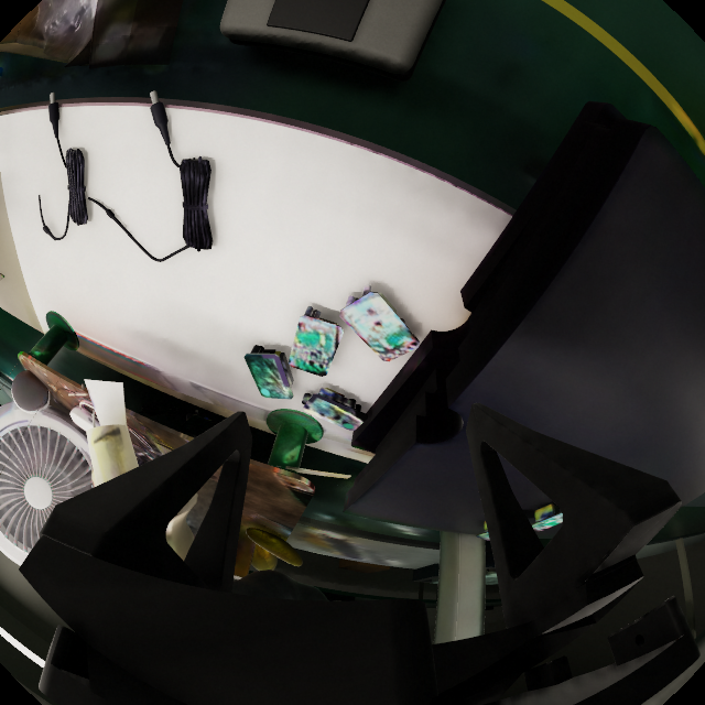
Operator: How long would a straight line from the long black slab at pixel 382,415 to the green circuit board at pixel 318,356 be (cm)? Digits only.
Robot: 9.5
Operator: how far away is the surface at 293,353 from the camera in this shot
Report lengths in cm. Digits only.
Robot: 29.0
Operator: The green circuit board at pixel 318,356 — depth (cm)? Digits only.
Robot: 28.8
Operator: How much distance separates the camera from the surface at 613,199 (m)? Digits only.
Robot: 0.092
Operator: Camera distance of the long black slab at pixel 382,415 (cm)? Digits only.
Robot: 32.7
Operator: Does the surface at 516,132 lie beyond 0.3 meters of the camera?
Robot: Yes
